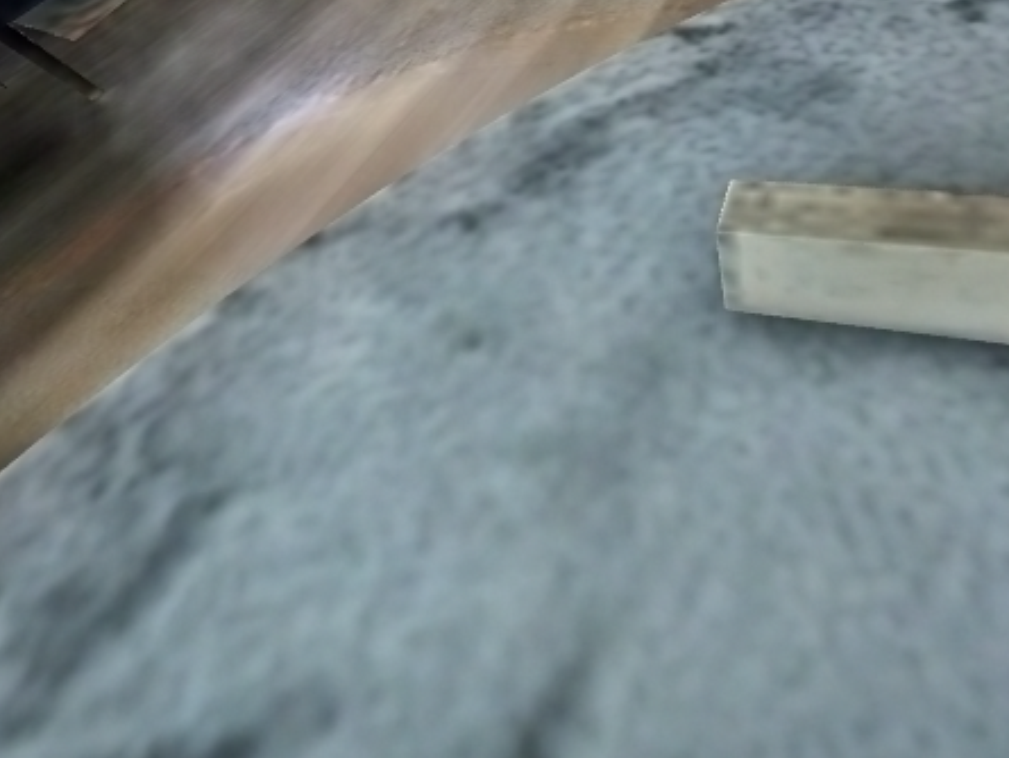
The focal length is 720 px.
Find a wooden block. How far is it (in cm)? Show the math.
Location: (808, 246)
Opposite edges: (956, 337), (964, 193)
Size in the image = √((964 − 956)² + (337 − 193)²) = 144 px
Real size ≈ 2.8 cm
Distance from the camera = focal length × real size / size in the image = 720 × 2.8 / 144 = 14.0 cm
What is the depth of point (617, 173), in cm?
19.2
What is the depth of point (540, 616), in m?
0.121
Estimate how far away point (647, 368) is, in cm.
15.0
